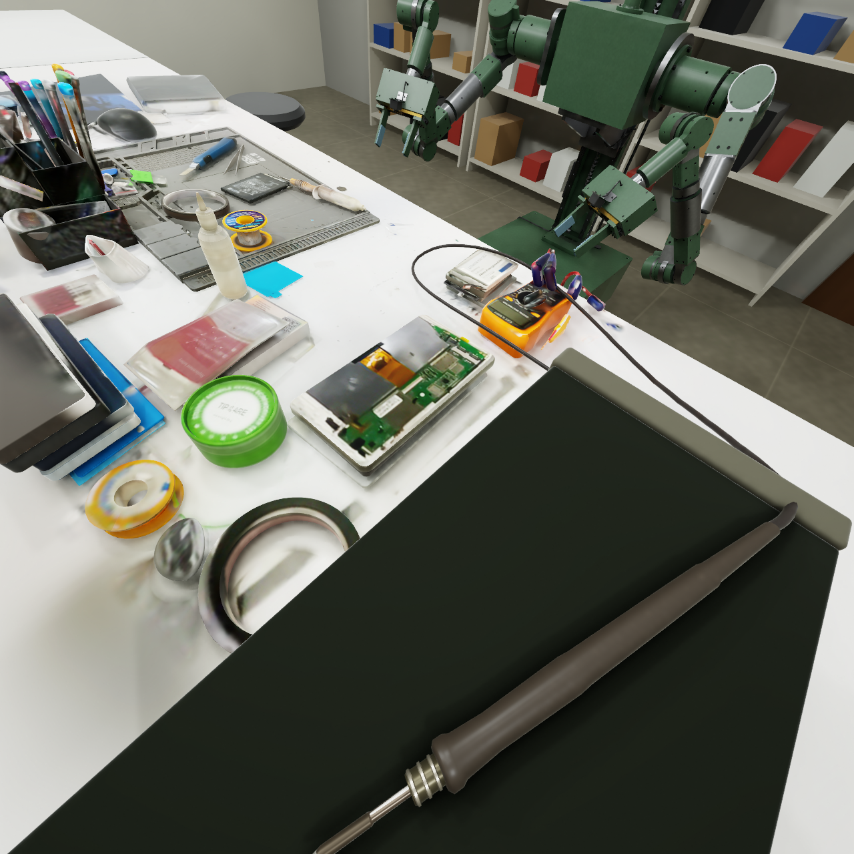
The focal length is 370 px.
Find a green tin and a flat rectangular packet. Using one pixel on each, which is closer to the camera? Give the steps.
Green tin: at (234, 424), depth ≈ 30.0 cm
Flat rectangular packet: at (230, 339), depth ≈ 36.0 cm
Depths: 30.0 < 36.0
Answer: green tin
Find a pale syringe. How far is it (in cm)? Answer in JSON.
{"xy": [335, 195], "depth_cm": 57.9}
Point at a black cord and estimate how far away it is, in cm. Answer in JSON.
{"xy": [733, 440], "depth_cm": 21.8}
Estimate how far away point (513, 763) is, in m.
0.095
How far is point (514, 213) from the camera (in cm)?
224.6
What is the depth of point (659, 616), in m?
0.110
